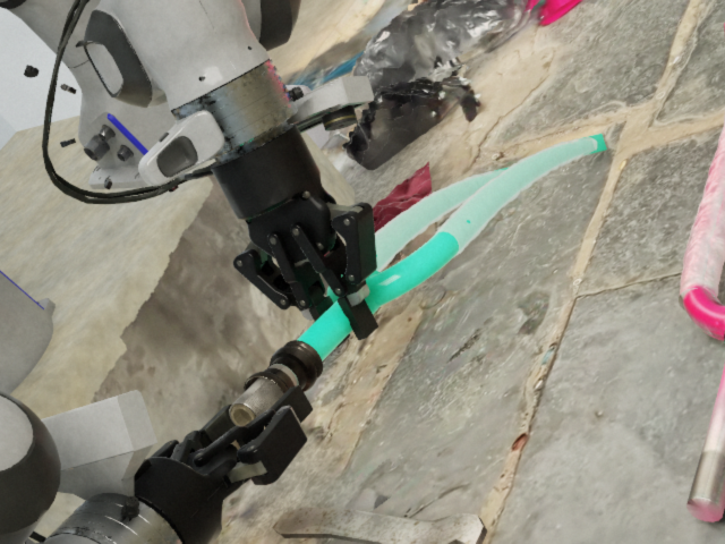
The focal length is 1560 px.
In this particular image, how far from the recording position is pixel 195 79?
1.163 meters

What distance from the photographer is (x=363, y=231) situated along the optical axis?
1.190 m

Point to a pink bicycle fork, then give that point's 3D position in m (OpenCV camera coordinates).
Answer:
[724,185], at (0.299, -0.072, 1.286)

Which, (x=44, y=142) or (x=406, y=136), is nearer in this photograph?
(x=44, y=142)

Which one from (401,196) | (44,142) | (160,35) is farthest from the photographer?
(401,196)

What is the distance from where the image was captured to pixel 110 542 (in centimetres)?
95.9

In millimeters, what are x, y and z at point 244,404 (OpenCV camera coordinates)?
(-85, 95, 1123)

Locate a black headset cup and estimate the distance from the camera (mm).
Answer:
[282, 355], 1173 mm

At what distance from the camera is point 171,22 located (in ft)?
3.774

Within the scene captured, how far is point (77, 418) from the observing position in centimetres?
98.9

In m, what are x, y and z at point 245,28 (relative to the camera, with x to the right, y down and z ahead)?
(-0.089, -0.184, 1.181)

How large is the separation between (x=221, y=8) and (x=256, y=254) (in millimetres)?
204

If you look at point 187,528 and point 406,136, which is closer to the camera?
point 187,528

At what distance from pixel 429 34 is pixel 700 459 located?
0.929 m

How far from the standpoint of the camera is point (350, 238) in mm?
1188

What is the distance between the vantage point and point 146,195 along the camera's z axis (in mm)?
1340

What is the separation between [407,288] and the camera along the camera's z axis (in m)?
1.251

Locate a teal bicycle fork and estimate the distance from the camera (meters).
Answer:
(402, 228), 1.399 meters

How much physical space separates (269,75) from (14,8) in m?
0.516

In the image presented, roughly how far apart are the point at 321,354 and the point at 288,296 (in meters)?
0.076
